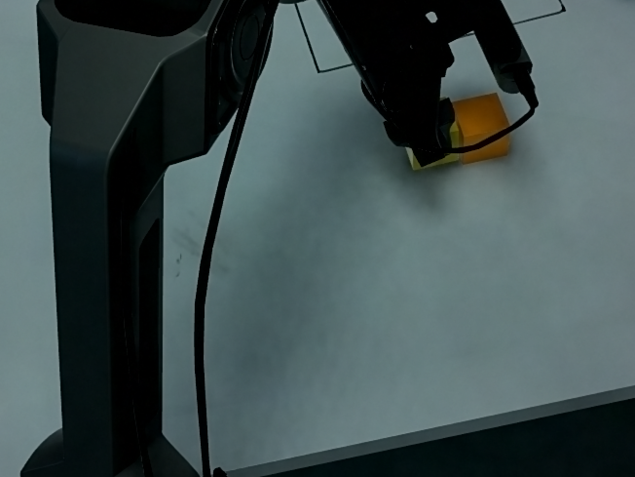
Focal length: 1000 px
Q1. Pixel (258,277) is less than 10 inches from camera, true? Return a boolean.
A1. False

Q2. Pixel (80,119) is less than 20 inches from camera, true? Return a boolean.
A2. True

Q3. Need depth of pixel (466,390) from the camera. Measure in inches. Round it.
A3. 30 inches

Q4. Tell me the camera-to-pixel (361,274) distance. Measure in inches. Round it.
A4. 33 inches

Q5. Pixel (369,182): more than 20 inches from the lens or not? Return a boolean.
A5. True

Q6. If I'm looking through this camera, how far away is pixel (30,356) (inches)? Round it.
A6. 32 inches

